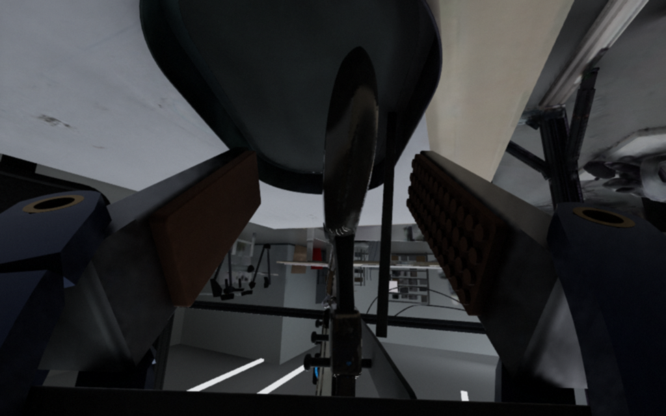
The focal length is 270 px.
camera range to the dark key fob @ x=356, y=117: 3.8 inches.
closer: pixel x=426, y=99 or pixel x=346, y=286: Pixel x=346, y=286.
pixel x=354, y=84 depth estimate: 4.1 inches.
